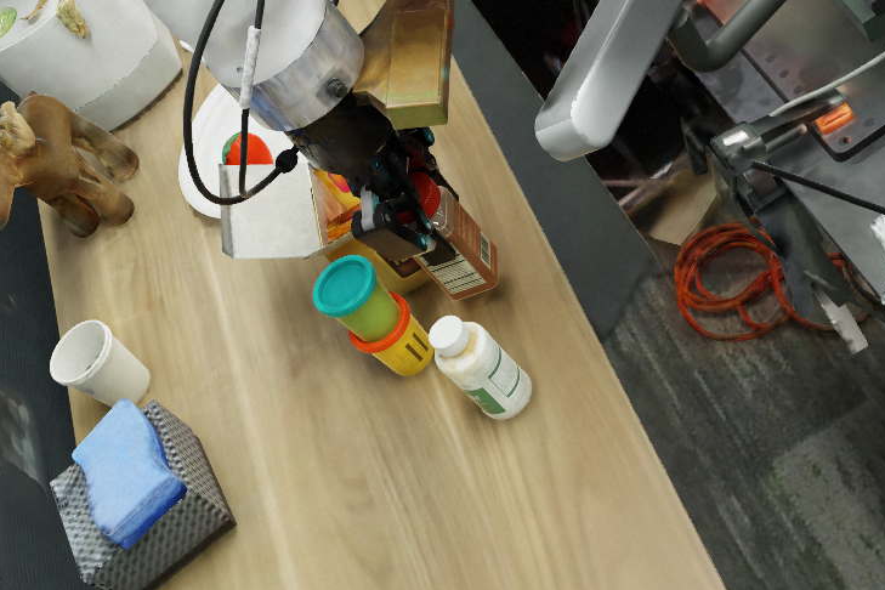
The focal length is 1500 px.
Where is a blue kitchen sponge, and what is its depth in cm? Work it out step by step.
Position in the image: (143, 482)
Endpoints: (89, 507), (161, 439)
Apparent size = sqrt((161 - 89)**2 + (507 - 439)**2) = 99 px
Real size ~ 7.4 cm
Depth = focal length * real size / apparent size = 1500 * 7.4 / 99 = 112.1 cm
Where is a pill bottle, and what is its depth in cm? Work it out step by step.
Position in the image: (476, 378)
Endpoints: (465, 393), (506, 352)
Apparent size = sqrt((506 - 465)**2 + (393 - 352)**2) = 58 px
Real size ~ 4.2 cm
Depth = focal length * real size / apparent size = 1500 * 4.2 / 58 = 108.6 cm
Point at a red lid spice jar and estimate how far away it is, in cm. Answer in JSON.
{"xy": [461, 274], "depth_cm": 113.4}
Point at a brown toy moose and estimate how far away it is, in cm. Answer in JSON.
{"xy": [45, 175], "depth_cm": 137.2}
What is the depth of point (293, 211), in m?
1.197
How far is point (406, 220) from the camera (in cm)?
107.8
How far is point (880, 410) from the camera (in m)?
2.200
